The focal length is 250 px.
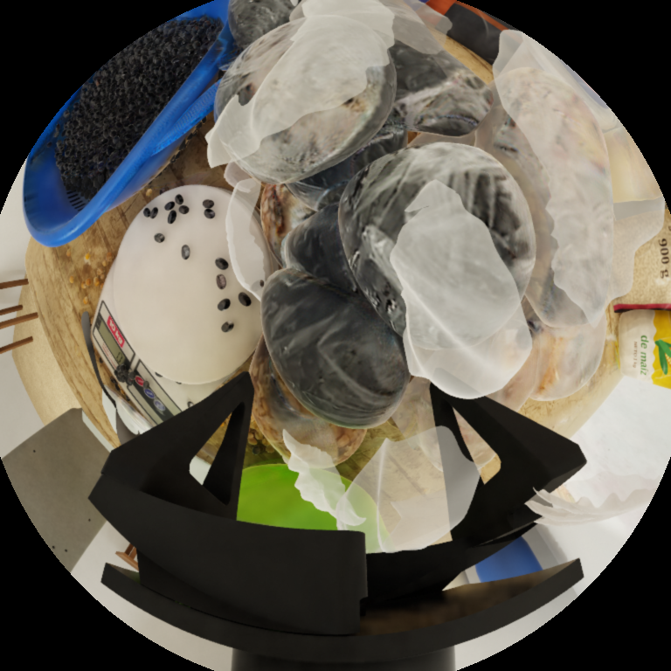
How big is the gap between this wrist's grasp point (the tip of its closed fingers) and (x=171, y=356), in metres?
0.138

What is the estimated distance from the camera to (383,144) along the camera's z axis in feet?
0.258

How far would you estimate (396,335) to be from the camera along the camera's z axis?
10.5 cm

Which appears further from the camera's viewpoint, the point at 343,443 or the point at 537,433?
the point at 343,443

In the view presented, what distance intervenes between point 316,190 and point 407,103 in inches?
2.30

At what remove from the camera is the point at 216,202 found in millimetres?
134

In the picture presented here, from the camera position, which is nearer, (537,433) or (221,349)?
(537,433)

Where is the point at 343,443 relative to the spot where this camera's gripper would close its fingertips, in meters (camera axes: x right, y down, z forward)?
(0.002, 0.044, 0.026)

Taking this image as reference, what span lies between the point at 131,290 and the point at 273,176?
15.9cm

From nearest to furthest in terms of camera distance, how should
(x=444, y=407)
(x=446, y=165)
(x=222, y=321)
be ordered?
(x=446, y=165) < (x=444, y=407) < (x=222, y=321)

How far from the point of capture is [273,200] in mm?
132

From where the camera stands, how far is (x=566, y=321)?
0.238 ft

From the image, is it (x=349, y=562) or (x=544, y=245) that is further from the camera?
(x=544, y=245)

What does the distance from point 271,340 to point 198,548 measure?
0.301ft

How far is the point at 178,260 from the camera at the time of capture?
144 millimetres

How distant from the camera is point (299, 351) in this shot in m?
0.104

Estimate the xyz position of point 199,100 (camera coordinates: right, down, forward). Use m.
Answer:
(-0.067, -0.115, 0.067)

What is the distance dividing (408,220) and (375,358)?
0.184 feet

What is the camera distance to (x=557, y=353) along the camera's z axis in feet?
0.311

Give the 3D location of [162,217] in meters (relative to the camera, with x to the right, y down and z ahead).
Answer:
(-0.128, -0.087, 0.135)

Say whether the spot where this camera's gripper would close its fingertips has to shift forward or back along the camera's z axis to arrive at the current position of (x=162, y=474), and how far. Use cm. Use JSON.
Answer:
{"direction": "back", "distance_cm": 6.9}

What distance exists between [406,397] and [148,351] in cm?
20.3

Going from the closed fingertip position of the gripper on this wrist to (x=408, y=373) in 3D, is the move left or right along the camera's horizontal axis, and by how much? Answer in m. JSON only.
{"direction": "right", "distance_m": 0.030}

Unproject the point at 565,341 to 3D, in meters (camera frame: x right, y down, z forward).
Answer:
(0.123, 0.003, 0.090)

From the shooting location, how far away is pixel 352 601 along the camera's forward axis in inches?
0.93

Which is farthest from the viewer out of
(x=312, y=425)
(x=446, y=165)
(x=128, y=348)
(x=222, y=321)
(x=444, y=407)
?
(x=128, y=348)

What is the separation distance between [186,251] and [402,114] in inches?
5.87
